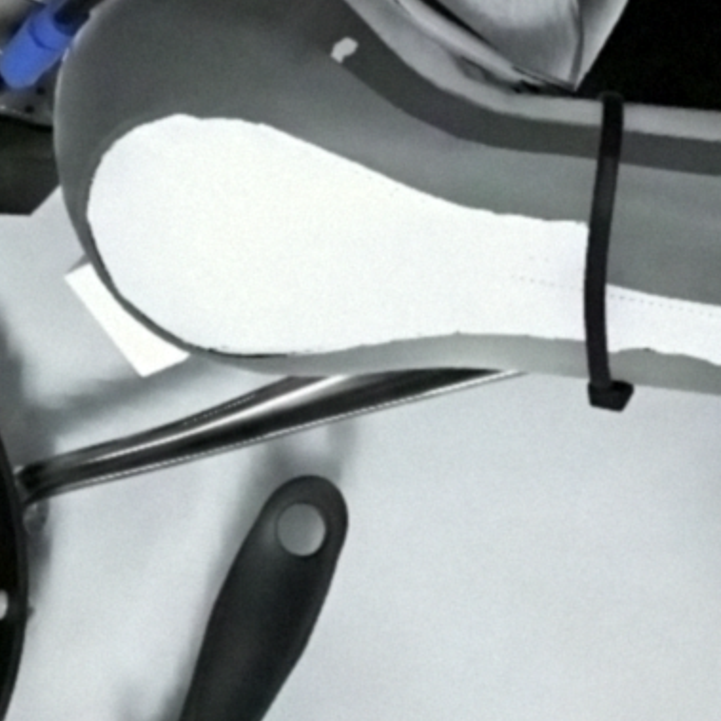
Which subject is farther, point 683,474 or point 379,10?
point 683,474

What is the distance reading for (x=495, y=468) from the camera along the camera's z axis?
0.849 meters

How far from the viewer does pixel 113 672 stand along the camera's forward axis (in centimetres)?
78.9

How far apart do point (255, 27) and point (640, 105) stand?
8.2cm

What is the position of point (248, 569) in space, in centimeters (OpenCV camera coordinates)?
(-3.6, 6.8, 72.6)

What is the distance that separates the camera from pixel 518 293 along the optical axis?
47.8 centimetres

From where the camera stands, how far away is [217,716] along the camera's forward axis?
71.7 centimetres

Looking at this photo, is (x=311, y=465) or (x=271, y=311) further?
(x=311, y=465)

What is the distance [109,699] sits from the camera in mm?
786

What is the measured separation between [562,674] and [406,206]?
15.47 inches

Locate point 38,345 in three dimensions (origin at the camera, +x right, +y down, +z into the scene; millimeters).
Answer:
(-119, -6, 824)

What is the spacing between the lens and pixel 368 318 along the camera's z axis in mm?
489

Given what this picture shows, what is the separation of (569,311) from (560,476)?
0.381 metres

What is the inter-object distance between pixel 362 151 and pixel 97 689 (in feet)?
1.213

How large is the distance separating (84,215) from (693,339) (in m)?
0.137

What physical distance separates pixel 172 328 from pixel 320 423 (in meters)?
0.232

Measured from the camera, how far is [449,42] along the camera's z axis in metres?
0.482

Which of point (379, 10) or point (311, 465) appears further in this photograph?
point (311, 465)

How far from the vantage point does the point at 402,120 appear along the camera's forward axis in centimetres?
46.4

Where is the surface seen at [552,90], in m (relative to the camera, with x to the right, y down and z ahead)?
(0.041, -0.058, 0.484)

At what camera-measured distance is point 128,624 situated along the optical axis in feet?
2.612
